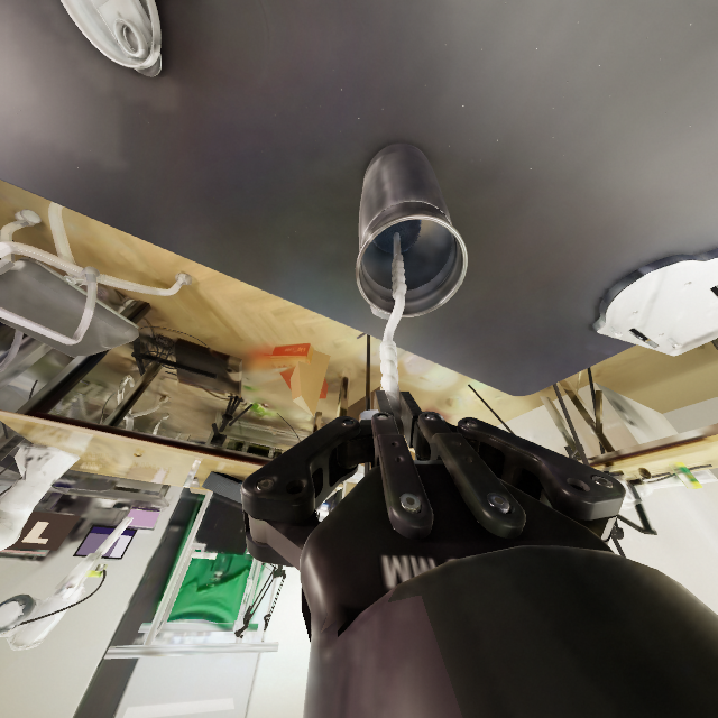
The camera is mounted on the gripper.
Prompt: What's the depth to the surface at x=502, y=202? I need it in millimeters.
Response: 341

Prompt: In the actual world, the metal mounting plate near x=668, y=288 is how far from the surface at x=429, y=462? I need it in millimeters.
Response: 601

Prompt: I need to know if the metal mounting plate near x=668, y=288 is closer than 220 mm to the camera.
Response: No

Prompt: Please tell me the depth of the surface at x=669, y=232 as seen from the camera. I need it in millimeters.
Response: 358

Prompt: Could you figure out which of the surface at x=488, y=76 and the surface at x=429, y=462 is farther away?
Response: surface at x=488, y=76

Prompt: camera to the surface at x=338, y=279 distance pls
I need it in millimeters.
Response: 450

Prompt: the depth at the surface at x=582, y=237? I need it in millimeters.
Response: 370

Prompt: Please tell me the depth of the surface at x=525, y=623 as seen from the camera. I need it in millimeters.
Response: 28

